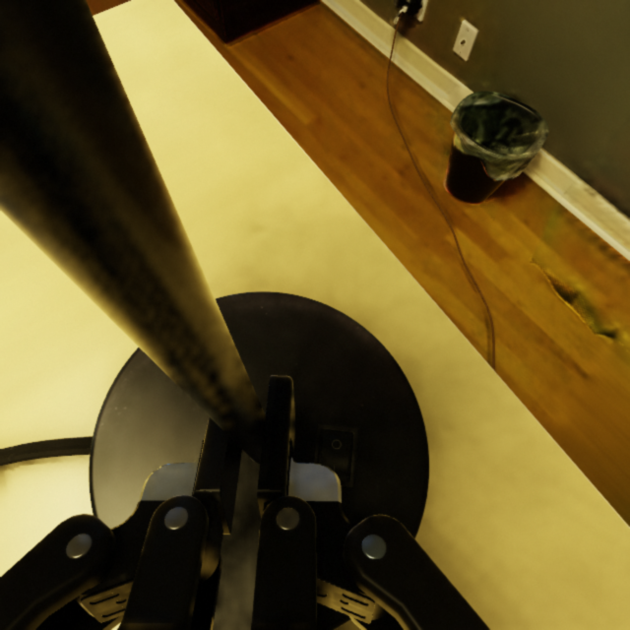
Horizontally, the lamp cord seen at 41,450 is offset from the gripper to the left.
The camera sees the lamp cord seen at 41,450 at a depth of 17.6 cm.
